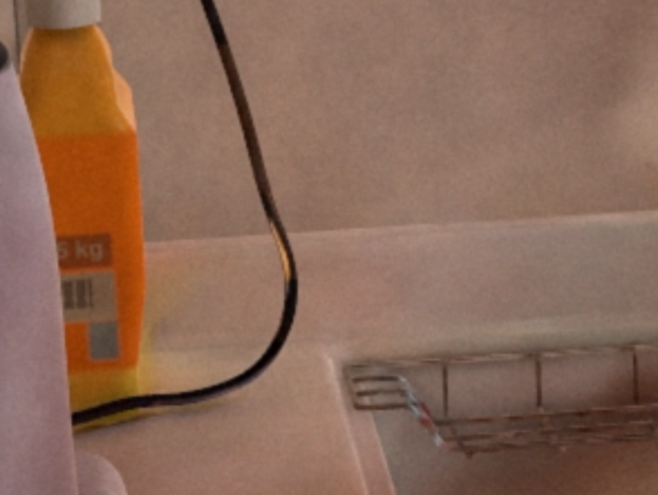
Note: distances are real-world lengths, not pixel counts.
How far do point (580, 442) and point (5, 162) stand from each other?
1.740ft

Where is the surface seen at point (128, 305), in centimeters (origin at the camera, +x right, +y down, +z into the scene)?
(-11.0, 3.2, 153.1)

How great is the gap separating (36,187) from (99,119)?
307 millimetres

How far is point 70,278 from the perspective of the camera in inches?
59.92

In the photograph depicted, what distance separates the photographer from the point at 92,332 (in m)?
1.535

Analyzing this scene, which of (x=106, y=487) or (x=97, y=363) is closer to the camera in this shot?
(x=106, y=487)

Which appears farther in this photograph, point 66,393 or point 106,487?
point 106,487

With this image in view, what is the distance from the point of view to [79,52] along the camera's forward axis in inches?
59.96

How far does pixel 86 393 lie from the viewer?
5.082 ft

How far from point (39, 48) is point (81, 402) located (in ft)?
0.648

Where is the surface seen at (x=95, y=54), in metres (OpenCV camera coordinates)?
(-0.128, -0.105, 1.524)

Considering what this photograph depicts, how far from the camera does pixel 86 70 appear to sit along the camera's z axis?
1.516 meters

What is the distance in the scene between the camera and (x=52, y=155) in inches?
59.14

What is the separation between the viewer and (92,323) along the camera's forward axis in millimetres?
1533

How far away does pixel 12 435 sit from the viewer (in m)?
1.193

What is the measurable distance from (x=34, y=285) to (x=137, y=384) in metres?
0.369

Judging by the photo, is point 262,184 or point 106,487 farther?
point 262,184

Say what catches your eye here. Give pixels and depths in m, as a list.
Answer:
- wire rack (424, 419): 1.601 m
- black cable (289, 307): 1.551 m
